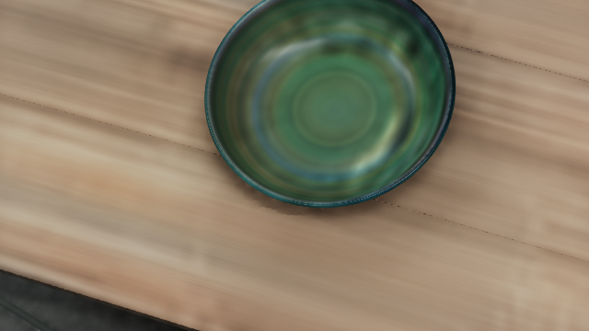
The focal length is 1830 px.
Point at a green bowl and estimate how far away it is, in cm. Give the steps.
Position in the image: (319, 63)
Edges: (204, 104), (454, 104)
Size in the image = 454 - 204 = 250 px
Physical size ~ 20.7 cm
Distance = focal length * physical size / size in the image = 1830 * 20.7 / 250 = 151.5 cm
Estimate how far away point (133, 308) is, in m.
1.501
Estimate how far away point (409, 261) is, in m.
1.481
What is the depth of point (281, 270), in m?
1.494
